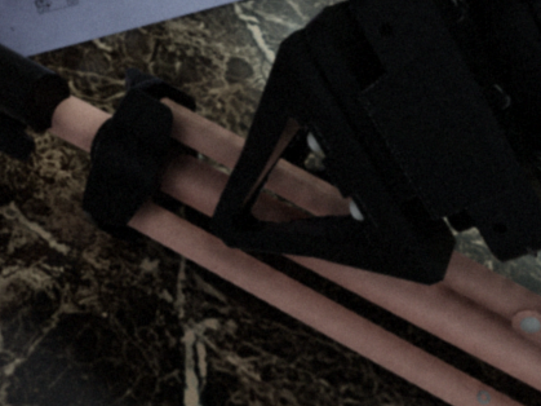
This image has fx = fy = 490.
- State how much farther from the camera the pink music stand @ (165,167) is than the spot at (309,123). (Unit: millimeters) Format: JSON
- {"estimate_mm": 81}
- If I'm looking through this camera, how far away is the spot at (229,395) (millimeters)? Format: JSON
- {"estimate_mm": 211}
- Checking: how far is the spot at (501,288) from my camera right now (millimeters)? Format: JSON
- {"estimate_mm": 165}
